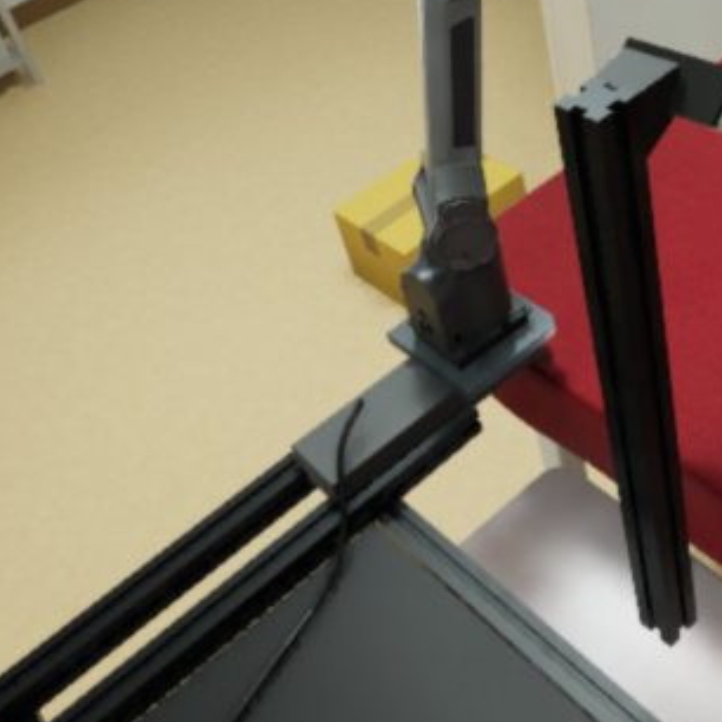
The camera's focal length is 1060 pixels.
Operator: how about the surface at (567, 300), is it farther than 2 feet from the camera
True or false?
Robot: True
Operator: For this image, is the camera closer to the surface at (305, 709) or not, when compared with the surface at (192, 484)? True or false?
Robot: True
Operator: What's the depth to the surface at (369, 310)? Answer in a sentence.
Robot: The z-distance from the camera to the surface at (369, 310) is 7.7 feet.
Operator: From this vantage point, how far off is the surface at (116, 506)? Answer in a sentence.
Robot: The camera sees the surface at (116, 506) at a depth of 7.0 feet.
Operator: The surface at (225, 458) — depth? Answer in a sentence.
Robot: The distance between the lens and the surface at (225, 458) is 7.0 feet.
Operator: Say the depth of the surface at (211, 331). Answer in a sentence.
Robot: The surface at (211, 331) is at a depth of 8.0 feet.
